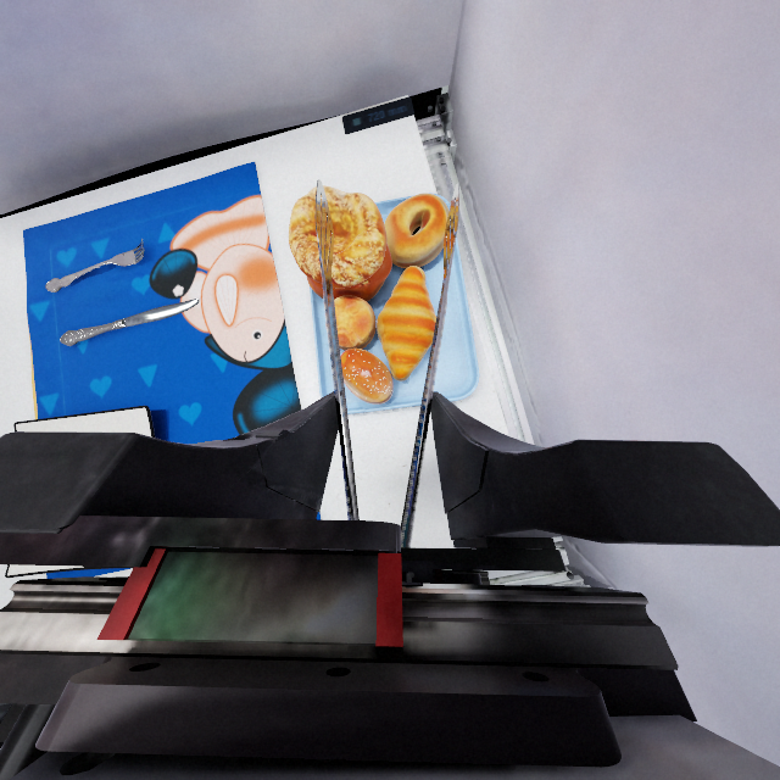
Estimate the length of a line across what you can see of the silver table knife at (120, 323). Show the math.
Real span ≈ 23.5 cm
Endpoints: (60, 341), (199, 300)
Span in the image = √((199 − 60)² + (341 − 300)²) = 145 px
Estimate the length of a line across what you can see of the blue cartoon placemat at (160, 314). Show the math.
Real span ≈ 42.2 cm
Endpoints: (29, 339), (280, 293)
Span in the image = √((280 − 29)² + (339 − 293)²) = 255 px
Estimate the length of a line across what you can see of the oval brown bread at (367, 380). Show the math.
Real span ≈ 6.9 cm
Endpoints: (367, 351), (367, 403)
Span in the image = 403 − 351 = 52 px
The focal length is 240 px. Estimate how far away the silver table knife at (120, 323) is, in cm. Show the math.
Depth = focal length × real span ÷ span in the image = 240 × 23.5 ÷ 145 = 38.9 cm
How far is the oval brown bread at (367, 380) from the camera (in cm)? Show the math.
Depth = focal length × real span ÷ span in the image = 240 × 6.9 ÷ 52 = 31.8 cm
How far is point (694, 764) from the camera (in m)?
0.02
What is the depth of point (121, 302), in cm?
38.0
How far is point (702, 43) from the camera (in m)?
0.13
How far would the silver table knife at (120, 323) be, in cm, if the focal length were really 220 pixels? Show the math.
Depth = focal length × real span ÷ span in the image = 220 × 23.5 ÷ 145 = 35.7 cm
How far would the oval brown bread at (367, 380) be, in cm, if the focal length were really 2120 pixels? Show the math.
Depth = focal length × real span ÷ span in the image = 2120 × 6.9 ÷ 52 = 281.3 cm
